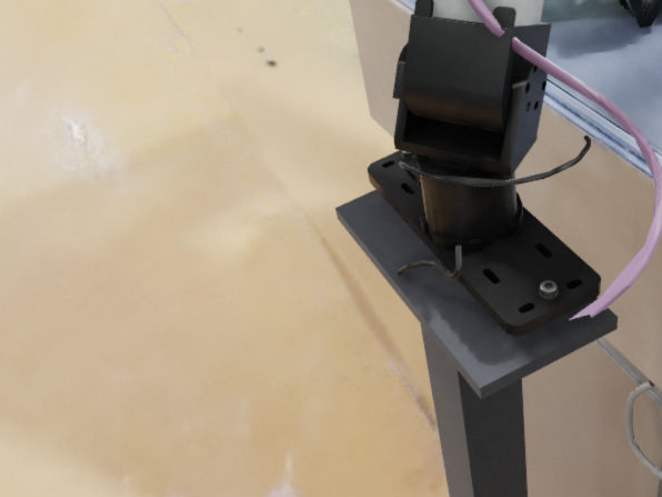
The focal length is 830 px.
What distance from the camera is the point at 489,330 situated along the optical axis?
21.73 inches

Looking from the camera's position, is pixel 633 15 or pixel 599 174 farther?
pixel 633 15

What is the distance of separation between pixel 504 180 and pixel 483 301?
78 millimetres

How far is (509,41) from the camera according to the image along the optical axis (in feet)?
1.57

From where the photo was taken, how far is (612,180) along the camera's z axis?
0.69 m

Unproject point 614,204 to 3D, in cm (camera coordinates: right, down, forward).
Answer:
(23.8, -3.7, 70.6)

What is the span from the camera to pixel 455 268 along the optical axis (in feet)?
1.77

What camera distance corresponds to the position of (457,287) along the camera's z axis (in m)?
0.58

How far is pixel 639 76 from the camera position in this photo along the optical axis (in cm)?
74.0

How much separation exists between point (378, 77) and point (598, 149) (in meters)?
0.44

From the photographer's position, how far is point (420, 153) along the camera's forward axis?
0.54m

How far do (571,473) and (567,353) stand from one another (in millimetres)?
631

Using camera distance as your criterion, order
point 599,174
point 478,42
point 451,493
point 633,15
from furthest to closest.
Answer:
1. point 451,493
2. point 633,15
3. point 599,174
4. point 478,42

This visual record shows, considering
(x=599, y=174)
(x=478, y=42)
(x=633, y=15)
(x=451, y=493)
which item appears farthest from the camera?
(x=451, y=493)

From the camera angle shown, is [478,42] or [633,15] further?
[633,15]

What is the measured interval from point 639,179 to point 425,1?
0.26 meters

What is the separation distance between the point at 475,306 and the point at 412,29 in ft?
0.62

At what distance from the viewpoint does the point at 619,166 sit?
676 millimetres

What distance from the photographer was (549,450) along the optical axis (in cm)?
114.7

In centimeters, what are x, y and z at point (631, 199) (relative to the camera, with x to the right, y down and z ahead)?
(24.3, -4.0, 68.1)

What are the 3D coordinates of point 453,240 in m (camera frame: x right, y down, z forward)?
(0.082, -0.005, 0.561)

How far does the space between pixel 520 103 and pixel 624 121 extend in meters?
0.06

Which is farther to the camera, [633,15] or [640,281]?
[633,15]
